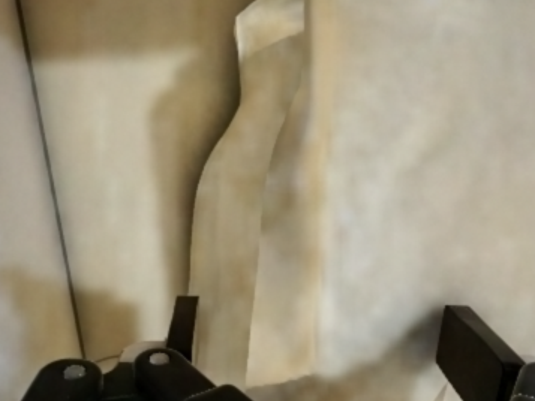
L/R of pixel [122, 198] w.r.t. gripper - left
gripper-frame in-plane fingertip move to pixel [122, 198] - 7.0 centimetres left, 3.5 centimetres up
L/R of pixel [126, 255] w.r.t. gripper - left
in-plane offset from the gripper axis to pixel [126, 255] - 7.0 centimetres left, 1.2 centimetres up
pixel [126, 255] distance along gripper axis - 2.7 centimetres
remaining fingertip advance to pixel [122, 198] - 2.7 centimetres
